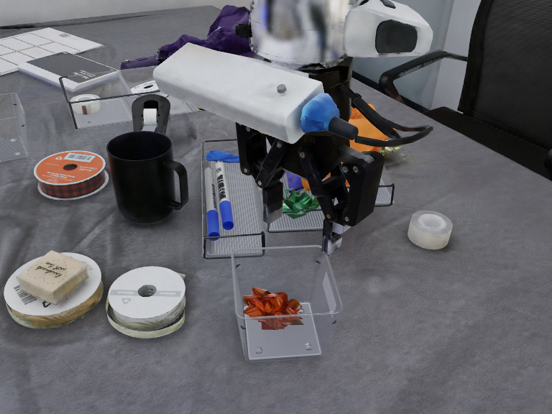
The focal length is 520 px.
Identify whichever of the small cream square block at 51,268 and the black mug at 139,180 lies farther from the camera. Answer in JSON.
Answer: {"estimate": "black mug"}
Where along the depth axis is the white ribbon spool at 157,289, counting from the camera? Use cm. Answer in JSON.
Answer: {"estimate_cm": 57.6}
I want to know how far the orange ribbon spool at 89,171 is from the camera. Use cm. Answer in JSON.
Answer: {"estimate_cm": 76.1}
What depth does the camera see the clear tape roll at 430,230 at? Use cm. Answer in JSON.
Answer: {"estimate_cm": 67.5}
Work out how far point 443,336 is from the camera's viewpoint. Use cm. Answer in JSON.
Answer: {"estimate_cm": 56.2}
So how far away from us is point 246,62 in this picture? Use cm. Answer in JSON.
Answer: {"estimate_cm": 34.6}
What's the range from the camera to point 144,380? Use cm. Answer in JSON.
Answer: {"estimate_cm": 50.1}
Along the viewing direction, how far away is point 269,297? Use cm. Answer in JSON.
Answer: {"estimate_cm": 53.7}
